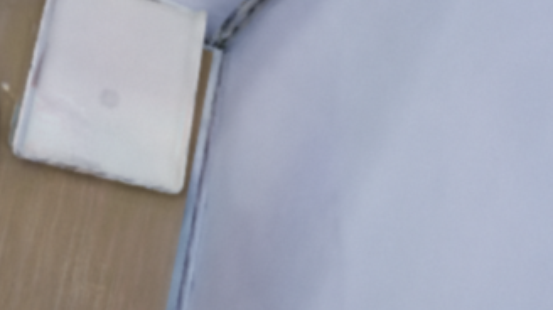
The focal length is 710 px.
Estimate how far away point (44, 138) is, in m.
1.19
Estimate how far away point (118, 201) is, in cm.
122.9
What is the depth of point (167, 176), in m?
1.28
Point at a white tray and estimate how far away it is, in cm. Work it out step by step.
Position in the image: (93, 122)
Opposite edges: (33, 54), (195, 92)
Size in pixels = sqrt((195 - 33)^2 + (92 - 54)^2) = 166 px
Real size ≈ 29.0 cm
Depth = focal length * real size / size in pixels = 710 * 29.0 / 166 = 124.0 cm
